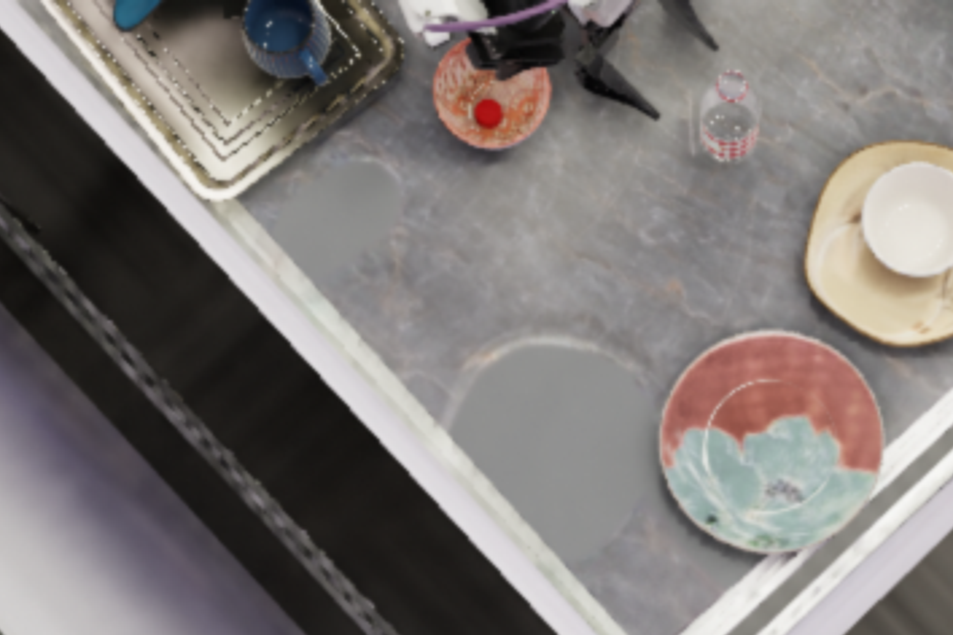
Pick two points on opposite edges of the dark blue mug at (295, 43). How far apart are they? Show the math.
Physical size ≈ 8.4 cm
Edges: (245, 43), (331, 43)
Size in the image = 331 - 245 = 86 px
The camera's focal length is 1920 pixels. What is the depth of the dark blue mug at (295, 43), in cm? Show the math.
Distance from the camera = focal length * physical size / size in the image = 1920 * 8.4 / 86 = 187.5 cm
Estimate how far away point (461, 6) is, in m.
1.63
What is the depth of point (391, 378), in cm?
192.6
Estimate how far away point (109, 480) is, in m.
1.61
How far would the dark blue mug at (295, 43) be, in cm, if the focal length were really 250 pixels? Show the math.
Distance from the camera = focal length * physical size / size in the image = 250 * 8.4 / 86 = 24.4 cm
